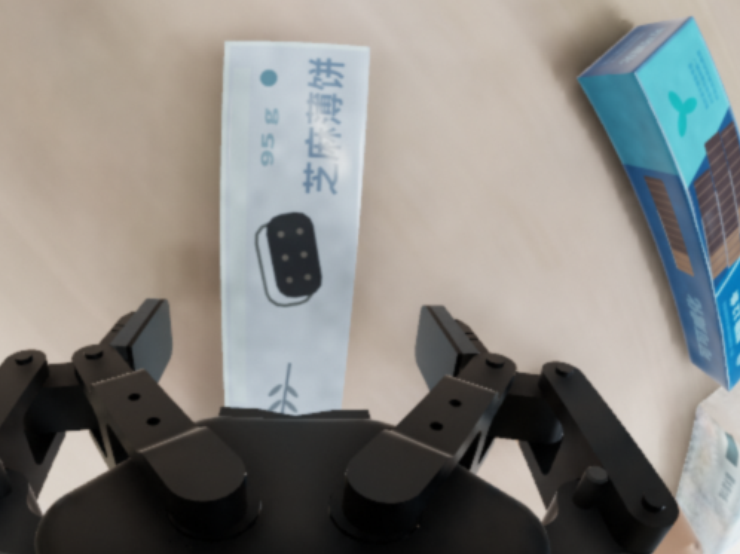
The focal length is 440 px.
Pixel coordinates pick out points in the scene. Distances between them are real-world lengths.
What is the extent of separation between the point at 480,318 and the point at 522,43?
0.13 meters

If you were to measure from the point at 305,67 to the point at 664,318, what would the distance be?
251mm

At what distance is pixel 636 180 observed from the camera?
0.639ft

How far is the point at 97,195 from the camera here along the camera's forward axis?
0.17 m

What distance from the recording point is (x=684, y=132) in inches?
6.00

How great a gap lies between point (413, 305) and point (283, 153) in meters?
0.10

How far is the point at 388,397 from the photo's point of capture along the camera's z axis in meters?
0.22

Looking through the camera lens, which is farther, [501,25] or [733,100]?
[733,100]

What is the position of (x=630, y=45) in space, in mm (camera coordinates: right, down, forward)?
(125, -103, 162)

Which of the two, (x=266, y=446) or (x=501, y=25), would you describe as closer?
(x=266, y=446)

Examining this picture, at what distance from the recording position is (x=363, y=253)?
0.631 feet

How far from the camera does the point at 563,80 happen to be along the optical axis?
180mm

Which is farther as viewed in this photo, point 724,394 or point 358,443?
point 724,394

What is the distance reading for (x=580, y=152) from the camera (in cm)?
19.2

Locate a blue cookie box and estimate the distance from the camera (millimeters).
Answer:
(690, 195), 162 millimeters

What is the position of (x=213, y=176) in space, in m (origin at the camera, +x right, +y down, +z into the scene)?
(-0.064, -0.042, 0.171)

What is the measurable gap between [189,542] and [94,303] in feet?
0.55

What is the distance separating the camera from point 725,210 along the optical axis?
0.555 ft

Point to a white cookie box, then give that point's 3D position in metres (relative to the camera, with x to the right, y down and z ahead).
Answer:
(271, 299), at (-0.032, 0.007, 0.142)
